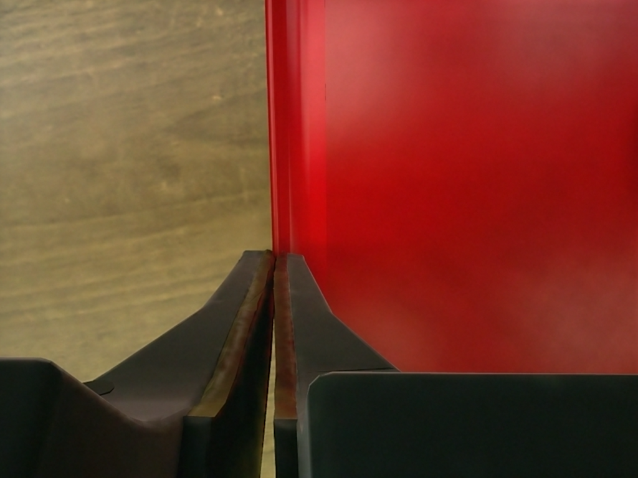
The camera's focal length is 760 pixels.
<question>From the camera, how far is point (449, 84), in mm?</question>
<answer>148</answer>
<question>Estimate how far from the lens point (583, 192) is. [mm]</question>
<answer>151</answer>
<question>is point (51, 304) behind point (599, 213) depth-wise
Write 1 for yes and 0 for no.</question>
<answer>1</answer>
